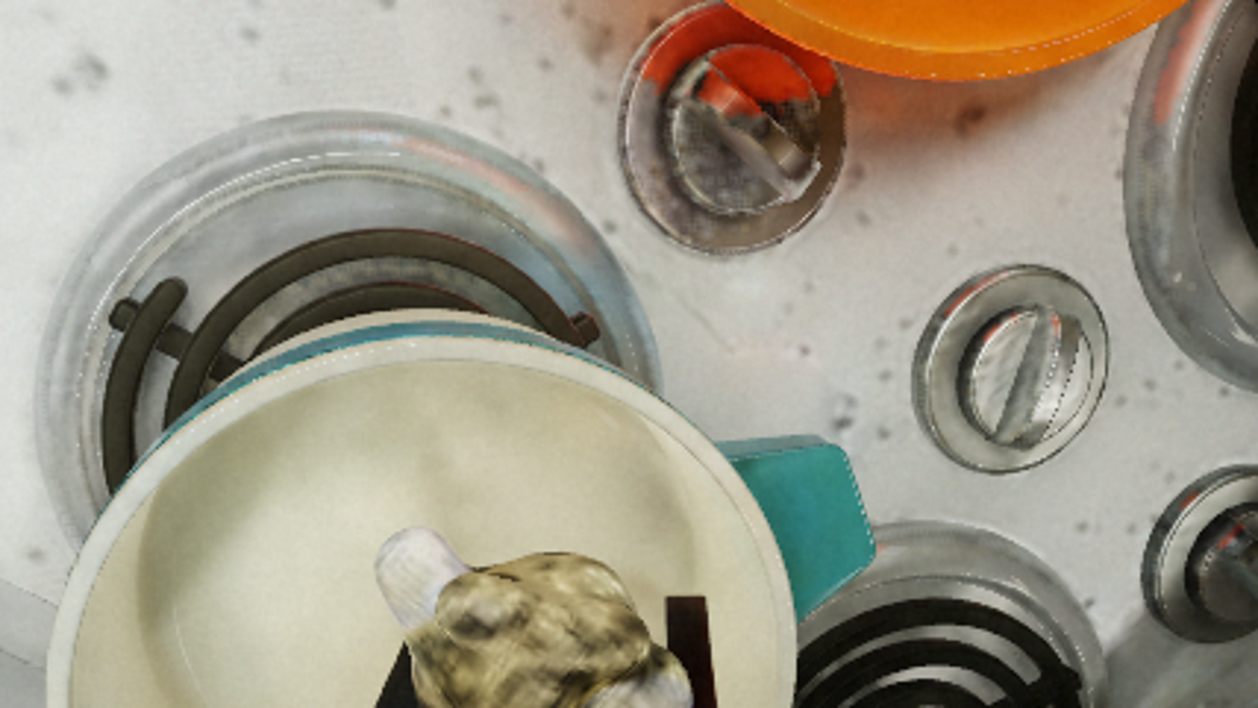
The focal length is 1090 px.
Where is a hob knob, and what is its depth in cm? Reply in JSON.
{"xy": [727, 124], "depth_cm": 22.3}
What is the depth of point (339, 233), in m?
0.214
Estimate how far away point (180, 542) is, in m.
0.220
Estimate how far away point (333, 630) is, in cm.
23.4
